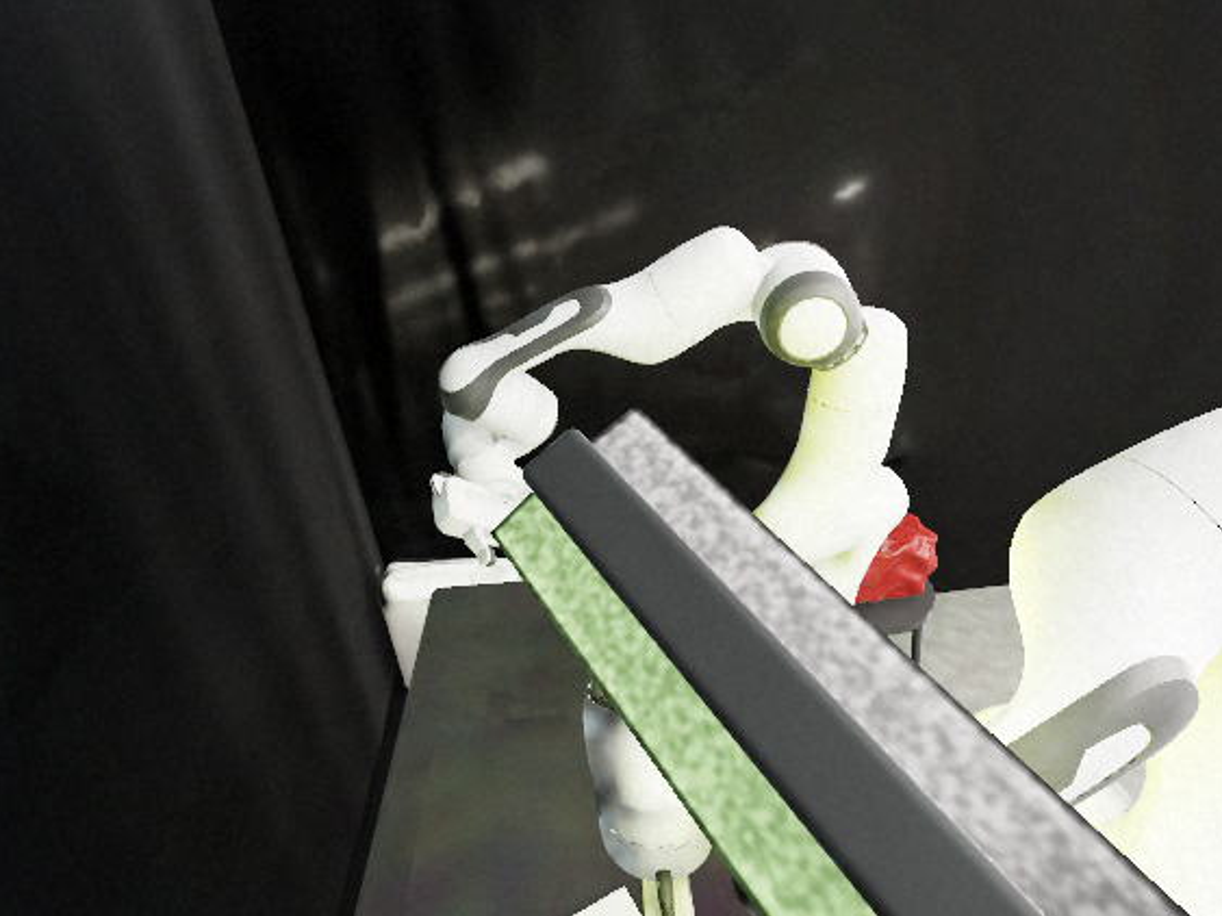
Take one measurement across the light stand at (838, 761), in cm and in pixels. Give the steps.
True span ≈ 13.7 cm
Edge pixels: (733, 877), (923, 670)
Span in the image = sqrt((923 - 733)^2 + (877 - 670)^2) = 281 px
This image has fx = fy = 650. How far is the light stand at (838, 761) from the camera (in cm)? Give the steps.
Depth = focal length * true span / span in the image = 650 * 13.7 / 281 = 31.7 cm
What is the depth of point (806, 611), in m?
0.35
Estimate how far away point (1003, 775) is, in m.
0.29
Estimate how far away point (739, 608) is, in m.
0.34
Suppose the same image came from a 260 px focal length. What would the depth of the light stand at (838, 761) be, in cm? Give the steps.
Depth = focal length * true span / span in the image = 260 * 13.7 / 281 = 12.7 cm
